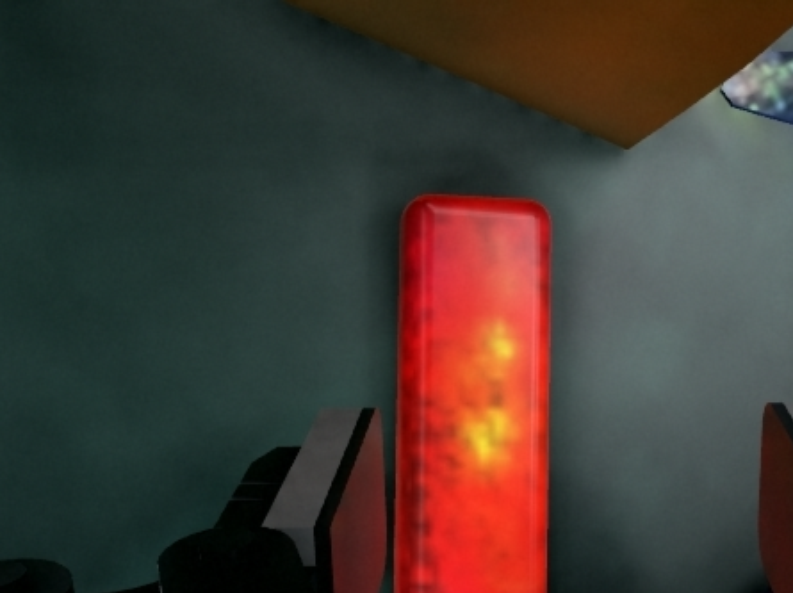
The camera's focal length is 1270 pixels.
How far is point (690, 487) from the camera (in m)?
0.222
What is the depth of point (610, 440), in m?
0.220
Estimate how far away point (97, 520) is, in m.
0.204
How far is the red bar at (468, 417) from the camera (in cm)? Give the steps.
Real size ≈ 2.5 cm
Edges: (397, 417), (548, 419)
Apparent size = √((548 - 397)² + (419 - 417)²) = 151 px
Depth = focal length · real size / apparent size = 1270 · 2.5 / 151 = 21.0 cm
